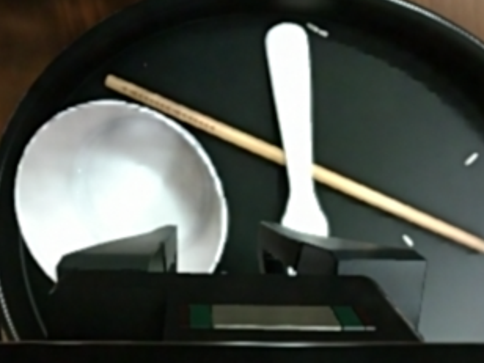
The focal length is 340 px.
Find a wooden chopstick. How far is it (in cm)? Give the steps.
Location: (225, 132)
Edge pixels: (107, 79), (285, 159)
Span in the image = √((285 - 107)² + (159 - 79)²) = 195 px
Actual span ≈ 11.7 cm
Distance from the camera = focal length × actual span / span in the image = 340 × 11.7 / 195 = 20.4 cm
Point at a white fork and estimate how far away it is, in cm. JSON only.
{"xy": [285, 85], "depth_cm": 18.9}
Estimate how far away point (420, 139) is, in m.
0.187
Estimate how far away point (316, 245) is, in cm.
8.6
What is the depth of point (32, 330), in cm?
25.8
